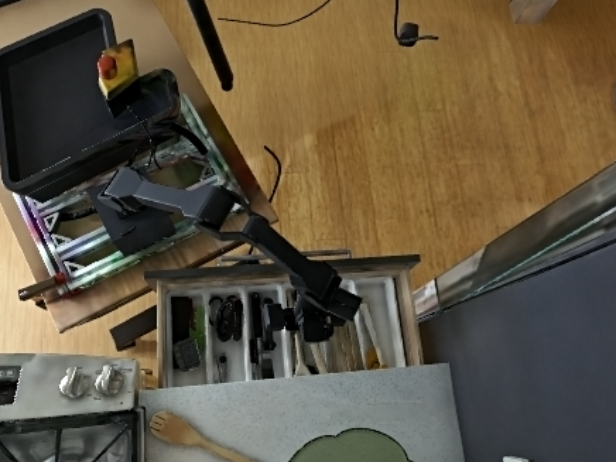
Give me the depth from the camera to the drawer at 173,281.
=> The camera is 1.19 m from the drawer at 173,281.
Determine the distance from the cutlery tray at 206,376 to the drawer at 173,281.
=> Estimated: 0.24 m.
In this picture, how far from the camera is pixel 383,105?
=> It's roughly 2.39 m from the lens.
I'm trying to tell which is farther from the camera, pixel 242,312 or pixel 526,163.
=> Pixel 526,163 is further away.
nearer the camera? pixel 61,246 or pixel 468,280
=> Pixel 468,280.
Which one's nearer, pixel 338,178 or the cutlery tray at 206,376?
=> The cutlery tray at 206,376 is nearer the lens.
